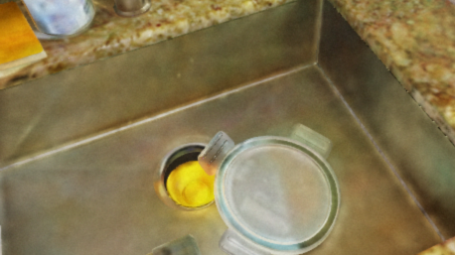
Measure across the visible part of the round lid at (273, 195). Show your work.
Actual size ≈ 16.4 cm
Edges: (216, 205), (339, 184)
Apparent size = √((339 − 216)² + (205 − 184)²) = 125 px
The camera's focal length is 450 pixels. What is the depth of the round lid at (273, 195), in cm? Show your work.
Depth = focal length × actual size ÷ apparent size = 450 × 16.4 ÷ 125 = 59.0 cm
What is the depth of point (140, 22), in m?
0.598
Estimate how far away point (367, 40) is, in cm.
57.5
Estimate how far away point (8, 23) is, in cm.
56.3
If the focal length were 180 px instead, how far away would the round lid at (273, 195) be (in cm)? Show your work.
Depth = focal length × actual size ÷ apparent size = 180 × 16.4 ÷ 125 = 23.6 cm
